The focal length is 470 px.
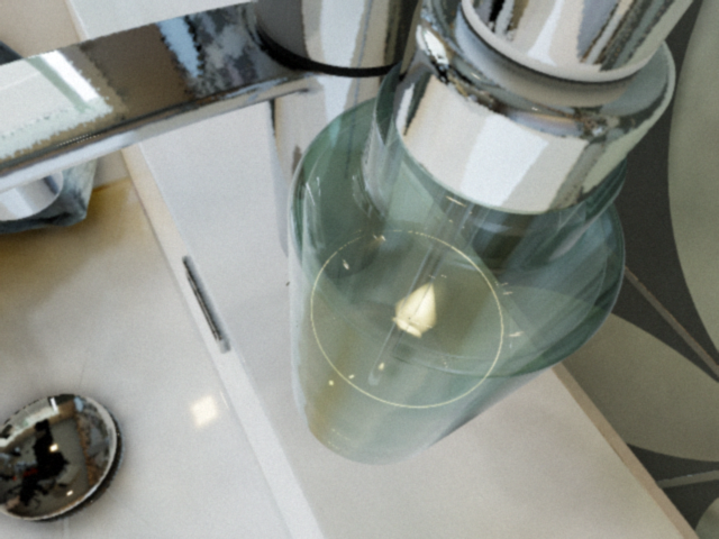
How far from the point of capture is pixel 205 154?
0.24m

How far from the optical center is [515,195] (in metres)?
0.07

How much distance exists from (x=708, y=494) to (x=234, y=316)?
19.0 centimetres

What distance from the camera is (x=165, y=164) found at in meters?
0.24

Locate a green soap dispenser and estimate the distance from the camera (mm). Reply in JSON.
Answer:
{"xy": [498, 217], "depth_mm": 66}

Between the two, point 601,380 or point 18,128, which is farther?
point 601,380

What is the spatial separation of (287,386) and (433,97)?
0.493 ft

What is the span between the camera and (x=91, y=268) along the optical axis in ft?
1.11

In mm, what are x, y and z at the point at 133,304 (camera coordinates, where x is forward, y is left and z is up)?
(330, 160, -25)

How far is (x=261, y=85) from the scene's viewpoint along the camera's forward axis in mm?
117

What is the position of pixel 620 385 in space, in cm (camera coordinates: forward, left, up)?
(18.1, -10.1, -4.5)

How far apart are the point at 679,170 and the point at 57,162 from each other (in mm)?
159

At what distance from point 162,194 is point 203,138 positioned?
1.64 inches

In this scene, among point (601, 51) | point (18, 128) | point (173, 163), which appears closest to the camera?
point (601, 51)

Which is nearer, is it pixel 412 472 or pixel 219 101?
pixel 219 101

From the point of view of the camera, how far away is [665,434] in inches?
6.72

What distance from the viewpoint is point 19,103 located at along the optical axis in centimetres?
10.8

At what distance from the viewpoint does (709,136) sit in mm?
121
